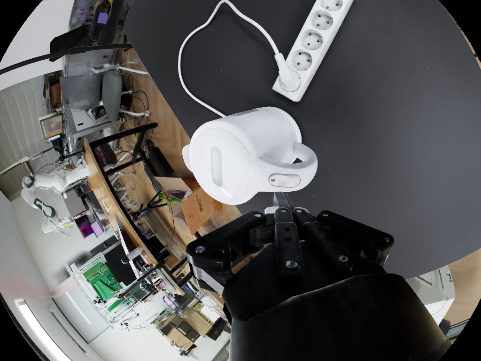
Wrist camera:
What's the left-right and up-down distance between where the gripper is pointing and the white electric kettle at [227, 170]? Measure in centimetres. Format: JSON Positive means right and down. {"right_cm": -5.6, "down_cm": -1.0}
Calculate the end-effector-frame translation, excluding approach, that aligns the gripper with the white power cord at [190, 95]. Measure in centimetres. Format: JSON Count right and down as positive. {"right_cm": -17.6, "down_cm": -14.7}
Is the white power strip at [320, 27] still farther away than 30 cm along the line the tool tip is pointing? Format: JSON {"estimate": false}
How far do I need to slide sideways to line up with the white power strip at [320, 27]? Measure in centimetres. Format: JSON Use signs: + is right. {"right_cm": 9.4}
Am I closer to point [387, 226] or to point [238, 117]? Format: JSON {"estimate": "point [238, 117]"}
Suppose you drive the end effector forward by 60 cm. Would you still come up short of the white power cord at [190, 95]? Format: JSON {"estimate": false}
